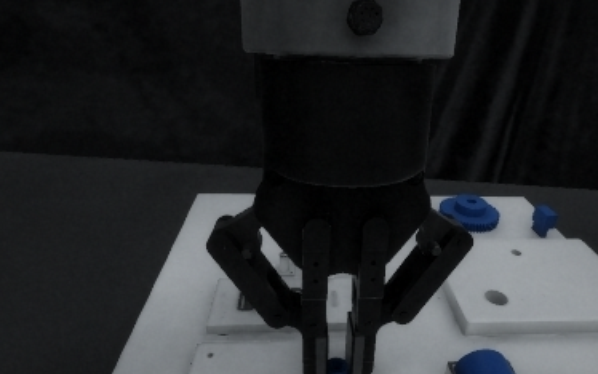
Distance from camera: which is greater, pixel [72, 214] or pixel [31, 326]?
pixel [72, 214]
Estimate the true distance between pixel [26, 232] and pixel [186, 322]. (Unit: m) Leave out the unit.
0.218
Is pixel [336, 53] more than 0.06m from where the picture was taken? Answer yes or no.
Yes.
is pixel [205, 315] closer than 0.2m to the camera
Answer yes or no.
No.
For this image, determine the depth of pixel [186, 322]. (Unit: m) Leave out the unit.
0.302
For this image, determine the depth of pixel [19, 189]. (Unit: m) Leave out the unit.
0.500
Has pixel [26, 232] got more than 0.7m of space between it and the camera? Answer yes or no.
No.
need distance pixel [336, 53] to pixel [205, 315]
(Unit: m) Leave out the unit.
0.232
